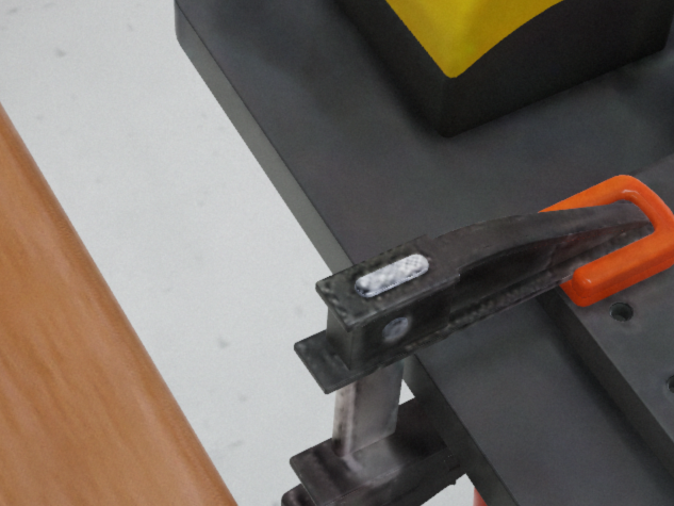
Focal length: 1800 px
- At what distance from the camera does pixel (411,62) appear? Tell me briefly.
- 0.515 m.
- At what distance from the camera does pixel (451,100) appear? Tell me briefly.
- 0.504 m.
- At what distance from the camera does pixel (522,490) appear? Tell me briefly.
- 0.449 m.
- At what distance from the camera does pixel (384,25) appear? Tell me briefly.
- 0.522 m.
